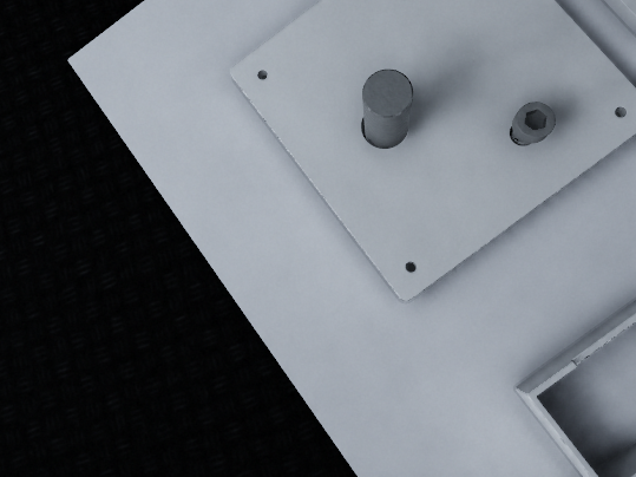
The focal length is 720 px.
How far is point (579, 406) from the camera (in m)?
0.244
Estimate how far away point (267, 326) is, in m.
0.265
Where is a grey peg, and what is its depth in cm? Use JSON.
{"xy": [386, 103], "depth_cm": 22.1}
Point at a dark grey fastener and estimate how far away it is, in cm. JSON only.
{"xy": [532, 116], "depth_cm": 23.8}
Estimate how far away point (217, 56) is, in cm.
28.5
